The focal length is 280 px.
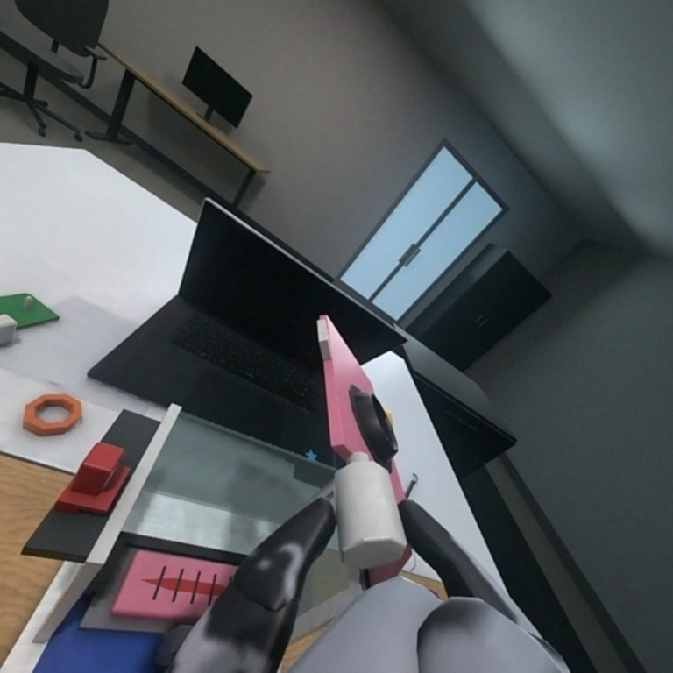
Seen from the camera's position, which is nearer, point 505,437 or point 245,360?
point 245,360

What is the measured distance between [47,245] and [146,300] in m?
0.16

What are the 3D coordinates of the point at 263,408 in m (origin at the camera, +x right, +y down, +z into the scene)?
(-0.121, 0.120, 0.466)

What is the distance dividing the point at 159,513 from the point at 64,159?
33.58 inches

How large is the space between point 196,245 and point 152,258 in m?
0.25

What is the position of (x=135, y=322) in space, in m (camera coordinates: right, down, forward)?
(-0.321, -0.023, 0.450)

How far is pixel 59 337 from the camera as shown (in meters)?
0.36

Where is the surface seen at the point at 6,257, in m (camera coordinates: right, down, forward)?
(-0.459, -0.110, 0.392)

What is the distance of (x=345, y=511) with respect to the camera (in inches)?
3.55

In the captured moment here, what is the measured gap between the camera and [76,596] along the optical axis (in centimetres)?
15.5

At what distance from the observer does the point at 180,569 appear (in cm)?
24.6

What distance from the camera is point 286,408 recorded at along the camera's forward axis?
1.643 ft

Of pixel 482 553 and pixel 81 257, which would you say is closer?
pixel 81 257

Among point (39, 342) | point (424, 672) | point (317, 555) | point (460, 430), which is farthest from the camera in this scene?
point (460, 430)

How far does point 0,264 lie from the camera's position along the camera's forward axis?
379 mm

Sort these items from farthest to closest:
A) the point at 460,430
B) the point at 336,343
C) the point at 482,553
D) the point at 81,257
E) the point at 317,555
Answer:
the point at 460,430
the point at 482,553
the point at 81,257
the point at 336,343
the point at 317,555

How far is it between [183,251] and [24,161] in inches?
12.38

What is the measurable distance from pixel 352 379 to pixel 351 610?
14.3 cm

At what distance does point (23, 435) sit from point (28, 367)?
85mm

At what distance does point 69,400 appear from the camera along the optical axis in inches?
11.86

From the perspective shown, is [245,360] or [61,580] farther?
[245,360]

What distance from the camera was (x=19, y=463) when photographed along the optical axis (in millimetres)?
253

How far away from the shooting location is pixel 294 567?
79mm
